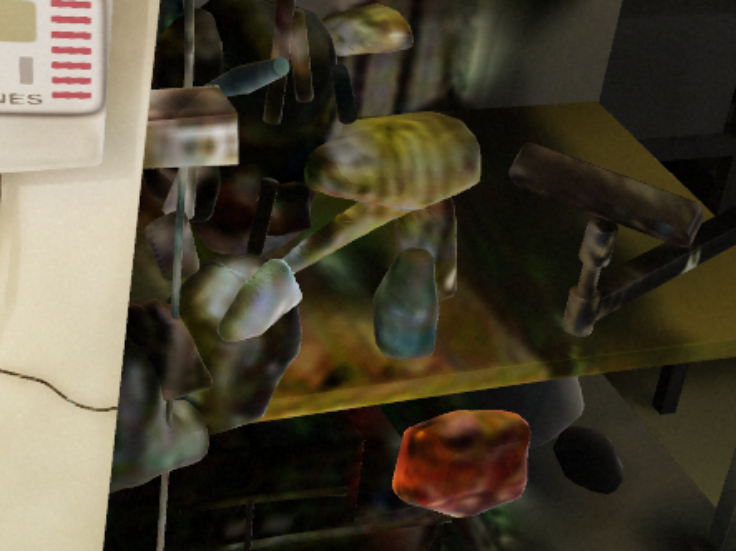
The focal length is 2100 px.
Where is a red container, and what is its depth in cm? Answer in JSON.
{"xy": [446, 462], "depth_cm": 227.5}
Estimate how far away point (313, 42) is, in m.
2.21
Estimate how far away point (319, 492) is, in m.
2.40
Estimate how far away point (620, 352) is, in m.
2.43
